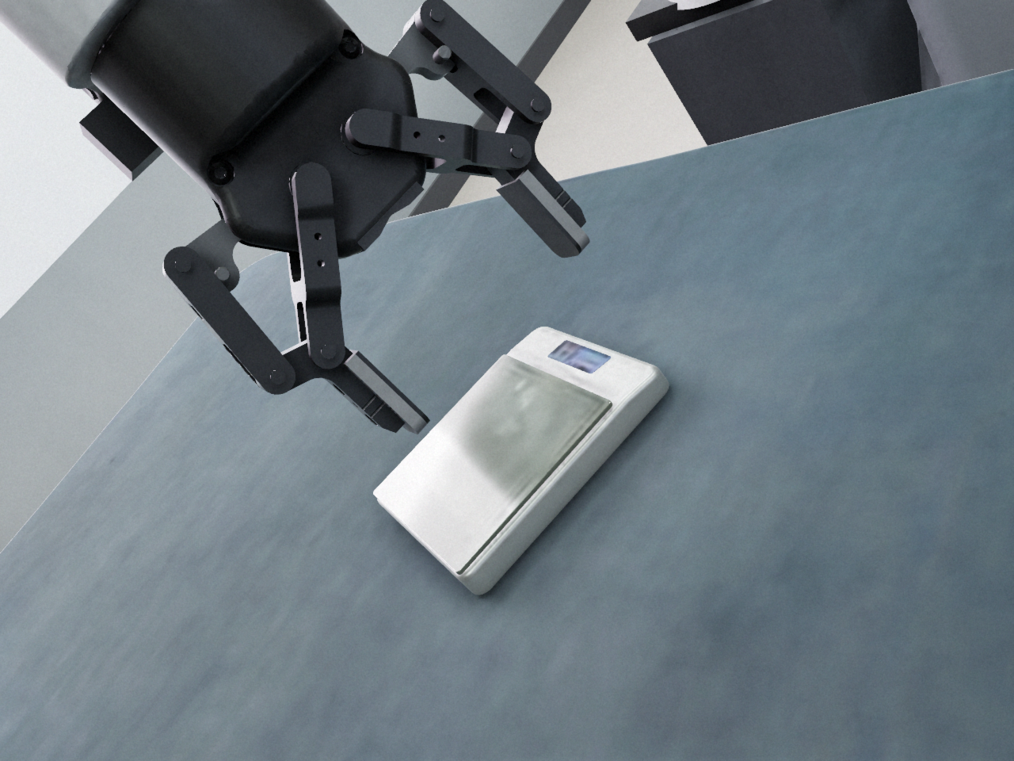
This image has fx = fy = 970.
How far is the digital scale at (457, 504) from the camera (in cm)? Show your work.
Actual span: about 12.6 cm
Opposite edges: (424, 547), (611, 350)
Span in the image = sqrt((611 - 424)^2 + (547 - 350)^2) = 272 px
Distance from the camera = focal length * actual span / span in the image = 970 * 12.6 / 272 = 44.9 cm
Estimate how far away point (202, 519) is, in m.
0.625
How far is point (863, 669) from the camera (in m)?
0.289
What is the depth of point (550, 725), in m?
0.344
